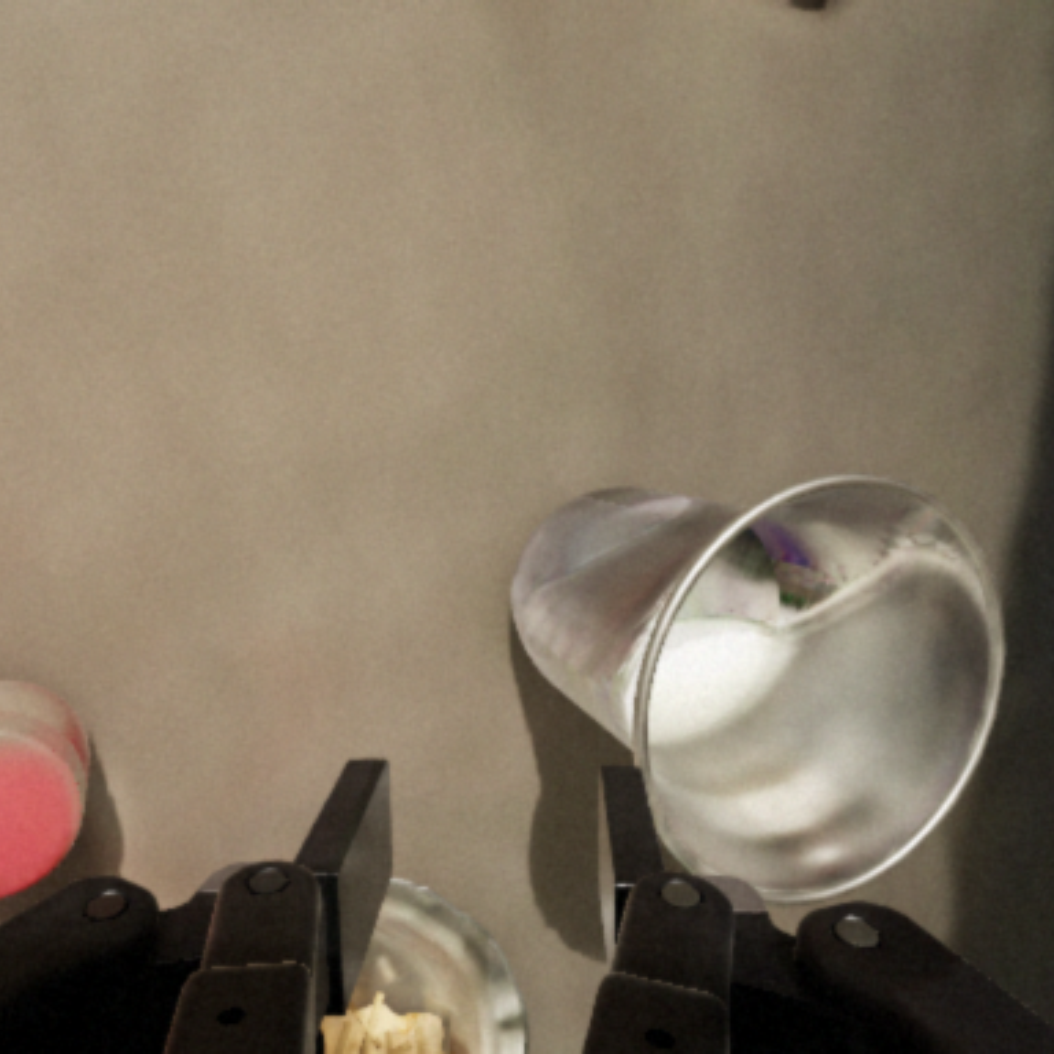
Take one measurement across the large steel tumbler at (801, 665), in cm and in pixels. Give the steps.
Physical span: about 12.2 cm
Edge pixels: (678, 494), (926, 839)
Span in pixels = sqrt((926 - 678)^2 + (839 - 494)^2) = 425 px
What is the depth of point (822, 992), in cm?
9.7
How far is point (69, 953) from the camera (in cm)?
10.0
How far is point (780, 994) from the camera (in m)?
0.100
